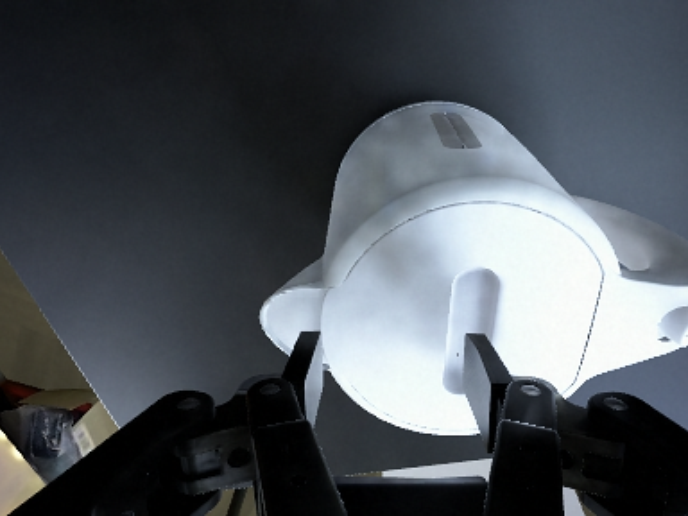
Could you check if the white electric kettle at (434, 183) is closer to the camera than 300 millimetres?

Yes

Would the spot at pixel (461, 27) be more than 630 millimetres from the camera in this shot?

No

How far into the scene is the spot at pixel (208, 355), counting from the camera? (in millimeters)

Approximately 400 millimetres

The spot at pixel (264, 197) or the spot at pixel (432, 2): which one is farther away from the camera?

The spot at pixel (264, 197)

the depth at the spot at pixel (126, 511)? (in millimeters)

Approximately 86 millimetres

